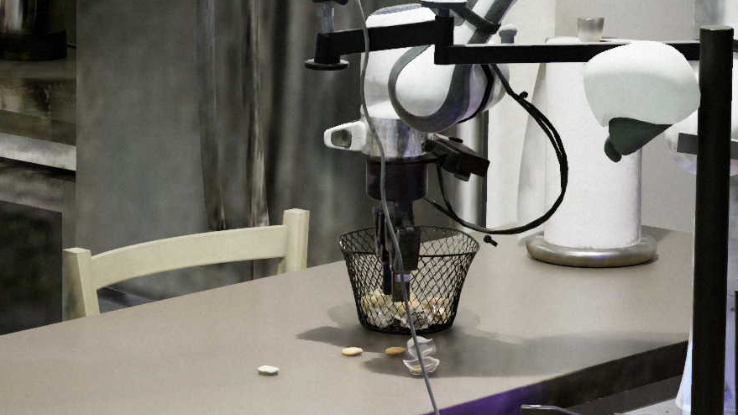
Q: Need depth of the white rounded casing at column 667, row 97 from the camera.
A: 345 cm from the camera.
Q: Is it more than 240 cm from the camera to the black basket at column 431, row 330?
A: Yes
Q: Depth estimate for the metal paper towel holder at column 644, row 251, please.
A: Around 471 cm.
Q: I want to know how far the wooden chair at column 174, row 254 is from the camera.
A: Approximately 479 cm.
